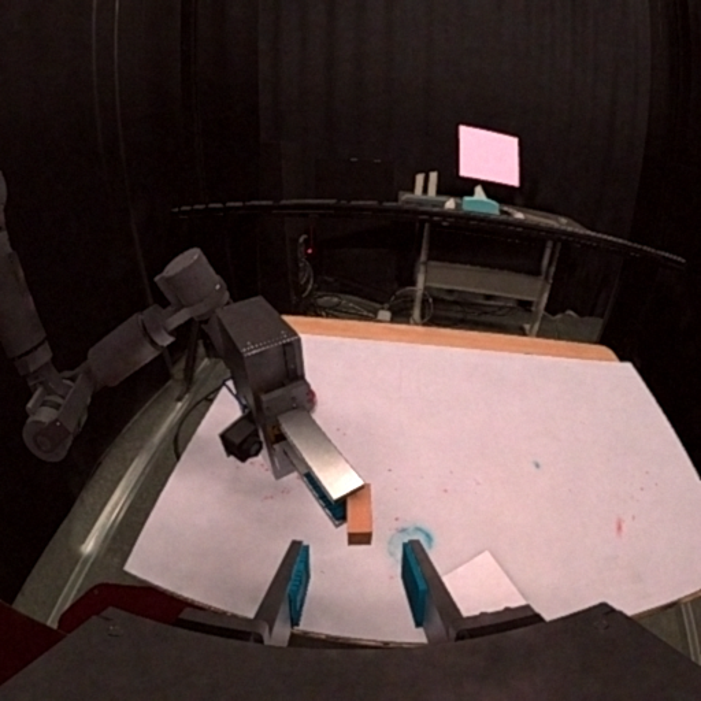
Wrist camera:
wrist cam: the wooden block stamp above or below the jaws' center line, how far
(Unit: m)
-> Up by 0.019 m
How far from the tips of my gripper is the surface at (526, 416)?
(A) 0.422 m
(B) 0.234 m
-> (A)
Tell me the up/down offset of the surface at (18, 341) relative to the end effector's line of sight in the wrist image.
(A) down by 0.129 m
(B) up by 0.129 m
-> (B)
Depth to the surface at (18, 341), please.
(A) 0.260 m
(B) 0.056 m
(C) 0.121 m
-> (A)
